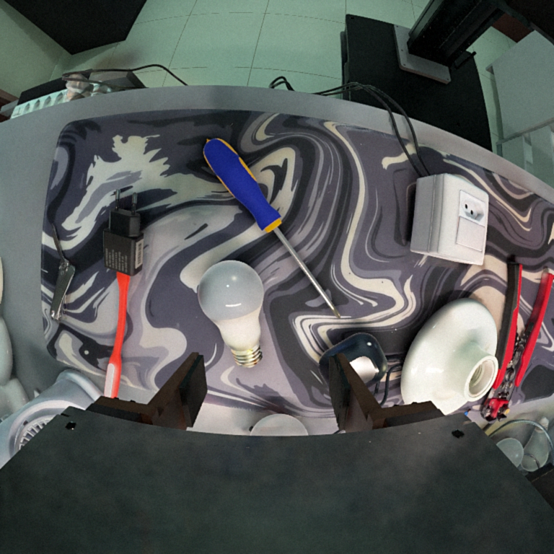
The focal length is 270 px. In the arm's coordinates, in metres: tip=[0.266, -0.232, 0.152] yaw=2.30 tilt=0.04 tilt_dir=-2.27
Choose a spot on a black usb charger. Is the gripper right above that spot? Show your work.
Black usb charger: pixel (125, 239)
Spot straight below the gripper: (271, 325)
Error right in the image ≈ -0.124 m
Error up in the image ≈ 0.081 m
Image right, in the arm's axes = (cos(yaw), sin(yaw)) = (cos(2.30), sin(2.30)) = (-0.666, 0.746)
Image up, in the arm's axes = (-sin(yaw), cos(yaw)) = (-0.746, -0.666)
Move = error right × image right + error up × image up = -0.124 × (-0.666, 0.746) + 0.081 × (-0.746, -0.666) = (0.022, -0.146) m
Goal = tip + move = (0.266, -0.232) + (0.022, -0.146) = (0.288, -0.378) m
Length of the move = √(0.022² + (-0.146)²) = 0.148 m
Lined up (within 0.02 m)? 0.148 ≥ 0.02, so no
